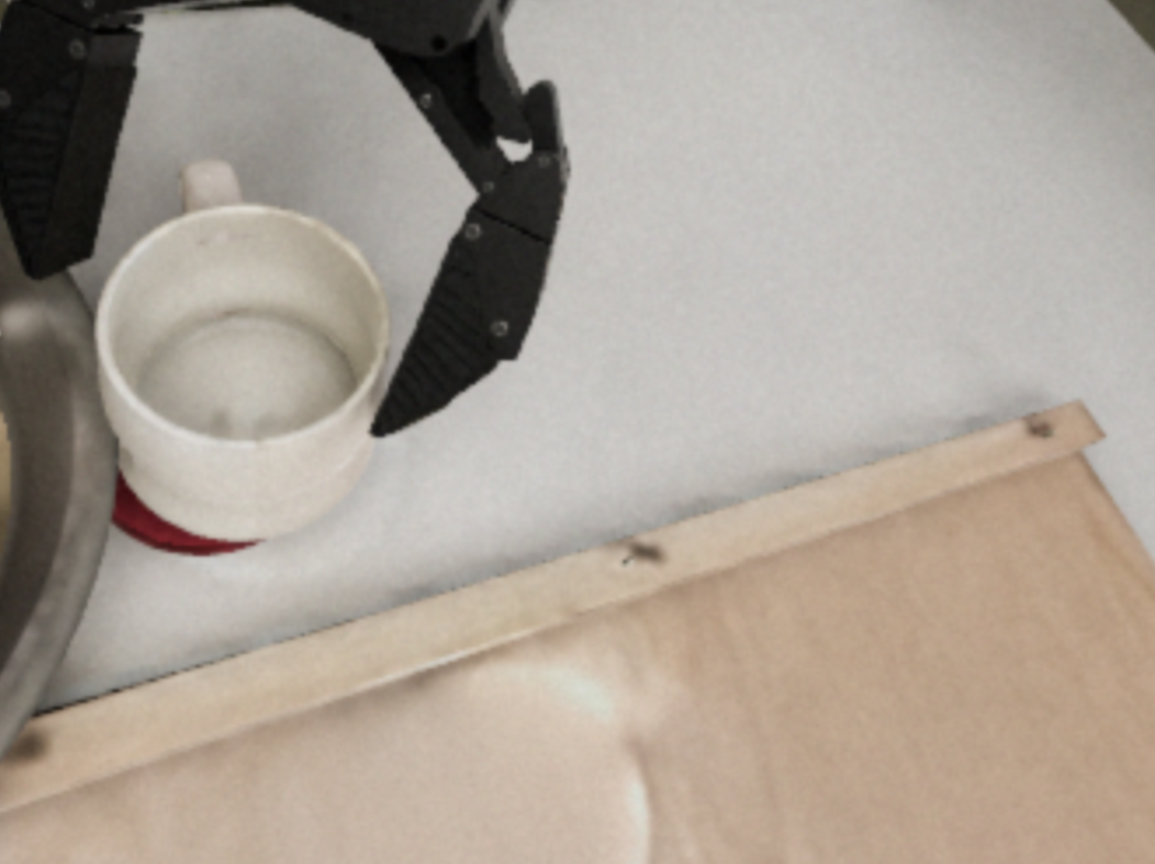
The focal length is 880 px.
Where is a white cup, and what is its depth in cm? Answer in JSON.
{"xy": [253, 355], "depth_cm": 33.1}
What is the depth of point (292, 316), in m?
0.334
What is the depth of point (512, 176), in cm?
22.6
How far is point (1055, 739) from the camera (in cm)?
33.7
